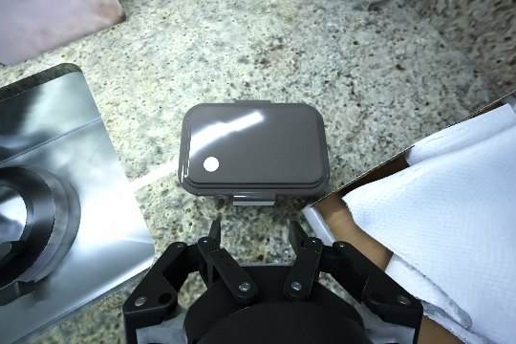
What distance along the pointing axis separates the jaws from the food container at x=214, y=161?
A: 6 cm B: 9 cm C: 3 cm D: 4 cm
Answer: C
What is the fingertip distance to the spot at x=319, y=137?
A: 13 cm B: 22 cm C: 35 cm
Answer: A
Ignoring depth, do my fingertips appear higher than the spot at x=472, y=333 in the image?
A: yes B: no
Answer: A
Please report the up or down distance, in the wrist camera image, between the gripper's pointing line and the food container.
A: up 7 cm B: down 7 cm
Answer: A
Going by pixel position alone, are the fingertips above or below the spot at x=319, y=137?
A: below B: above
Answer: A
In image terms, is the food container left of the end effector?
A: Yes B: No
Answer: A
